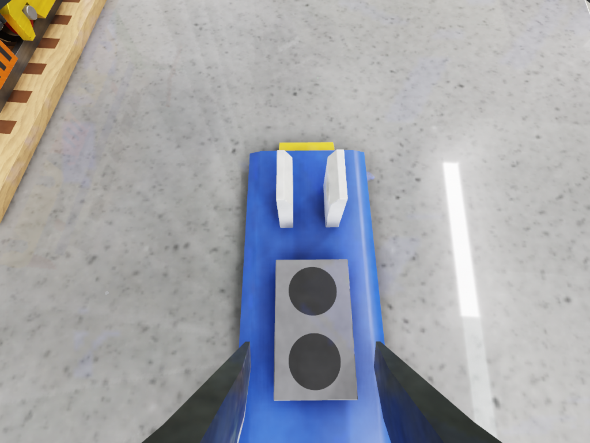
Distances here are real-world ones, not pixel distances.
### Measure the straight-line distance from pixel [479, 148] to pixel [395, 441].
15.7 centimetres

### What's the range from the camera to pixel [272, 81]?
19.8 centimetres

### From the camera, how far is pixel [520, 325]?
14.2 centimetres

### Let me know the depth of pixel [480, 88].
19.5 centimetres

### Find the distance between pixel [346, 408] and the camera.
11.6 centimetres

